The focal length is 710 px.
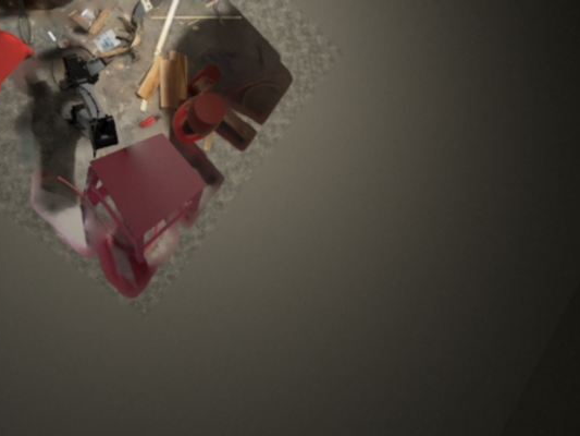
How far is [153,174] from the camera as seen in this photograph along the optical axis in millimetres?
2782

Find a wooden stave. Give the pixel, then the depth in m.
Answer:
(183,91), 3.170 m

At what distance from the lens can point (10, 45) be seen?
2804 millimetres

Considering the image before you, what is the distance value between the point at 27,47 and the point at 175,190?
2.733ft

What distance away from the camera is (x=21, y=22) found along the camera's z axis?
292.3 centimetres

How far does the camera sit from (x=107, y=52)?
3.032m

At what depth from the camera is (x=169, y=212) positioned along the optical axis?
2.794 meters

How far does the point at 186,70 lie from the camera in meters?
3.189

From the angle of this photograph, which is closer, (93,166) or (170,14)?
(93,166)

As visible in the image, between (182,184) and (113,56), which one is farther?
(113,56)

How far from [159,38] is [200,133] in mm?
501

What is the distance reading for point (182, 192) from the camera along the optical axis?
2.821 m

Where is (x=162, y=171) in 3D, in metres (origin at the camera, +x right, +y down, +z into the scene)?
(-0.501, -0.182, 2.797)

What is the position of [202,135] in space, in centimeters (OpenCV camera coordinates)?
(-37.3, -35.1, 303.8)

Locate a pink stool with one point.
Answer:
(124, 172)

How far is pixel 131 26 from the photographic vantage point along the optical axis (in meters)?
3.075

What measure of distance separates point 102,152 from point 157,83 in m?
0.391

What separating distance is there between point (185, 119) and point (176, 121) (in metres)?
0.108

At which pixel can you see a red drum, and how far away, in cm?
[196, 117], 289.2 cm
